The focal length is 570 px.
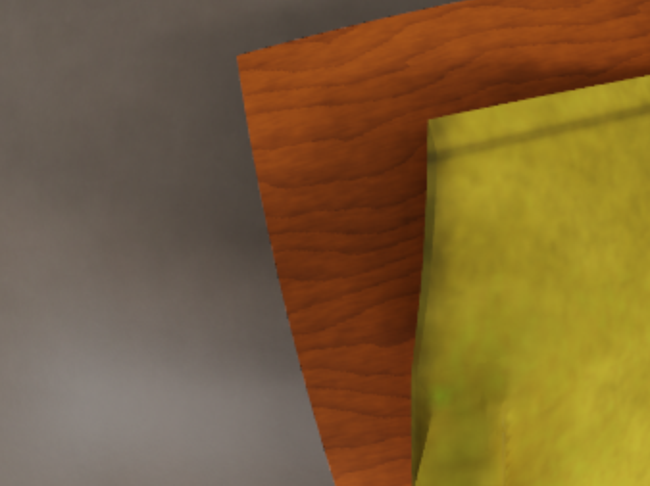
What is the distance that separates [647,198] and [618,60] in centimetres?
5.1

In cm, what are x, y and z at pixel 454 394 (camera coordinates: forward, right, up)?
(8.1, 1.9, -2.3)

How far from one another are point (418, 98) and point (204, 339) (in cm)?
17.2

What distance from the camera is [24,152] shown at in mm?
281

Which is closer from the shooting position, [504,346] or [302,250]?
[504,346]

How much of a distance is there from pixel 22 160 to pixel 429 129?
267 millimetres

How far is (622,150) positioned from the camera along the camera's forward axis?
0.298 feet

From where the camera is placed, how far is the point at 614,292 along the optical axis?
0.09 meters

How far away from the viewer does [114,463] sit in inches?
10.90

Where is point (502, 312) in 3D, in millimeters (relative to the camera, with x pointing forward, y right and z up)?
(86, 28, -11)

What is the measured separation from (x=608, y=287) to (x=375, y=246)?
59 mm

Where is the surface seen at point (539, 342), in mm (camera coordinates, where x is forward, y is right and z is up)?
(85, 33, -17)

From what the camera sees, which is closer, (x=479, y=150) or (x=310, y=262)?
(x=479, y=150)

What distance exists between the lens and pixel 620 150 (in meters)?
0.09

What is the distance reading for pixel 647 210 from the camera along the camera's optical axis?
93 mm

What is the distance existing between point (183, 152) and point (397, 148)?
0.507ft

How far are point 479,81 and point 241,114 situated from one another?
14.9 cm

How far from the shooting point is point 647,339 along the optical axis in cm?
9.5

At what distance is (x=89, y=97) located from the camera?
0.893ft

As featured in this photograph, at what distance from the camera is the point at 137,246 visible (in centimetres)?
26.8
